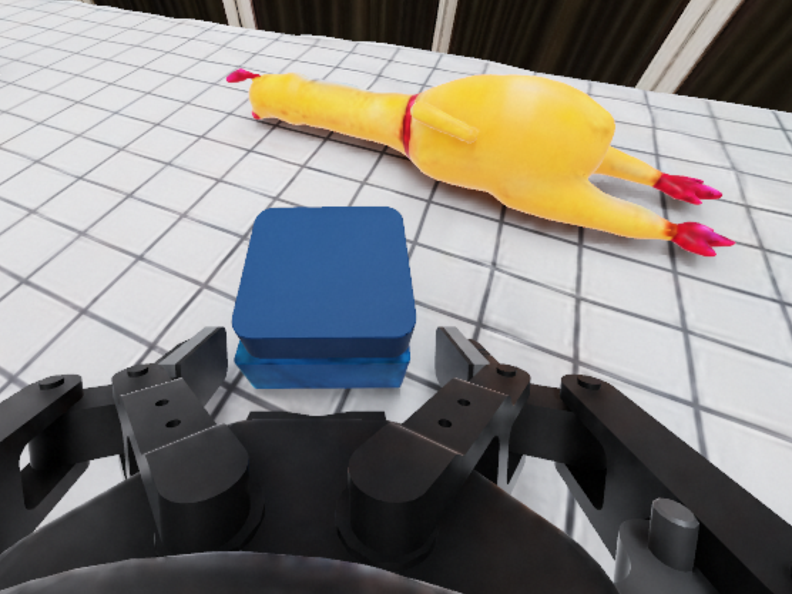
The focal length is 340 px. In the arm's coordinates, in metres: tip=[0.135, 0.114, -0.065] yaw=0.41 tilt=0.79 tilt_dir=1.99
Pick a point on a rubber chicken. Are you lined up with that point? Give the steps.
Rubber chicken: pixel (489, 137)
Where the gripper would land if lowered vertically: (333, 359)
Error right in the picture ≈ 0.084 m
Error up in the picture ≈ 0.103 m
Picture right, in the arm's axes = (cos(yaw), sin(yaw)) = (cos(0.41), sin(0.41)) = (0.917, 0.399)
Picture up, in the arm's axes = (-sin(yaw), cos(yaw)) = (-0.399, 0.917)
Move = error right × picture right + error up × picture up = 0.084 × (0.917, 0.399) + 0.103 × (-0.399, 0.917) = (0.036, 0.128) m
New position = tip + move = (0.135, 0.114) + (0.036, 0.128) = (0.171, 0.242) m
Distance to move = √(0.036² + 0.128²) = 0.133 m
Lined up (within 0.02 m)? 0.133 ≥ 0.02, so no
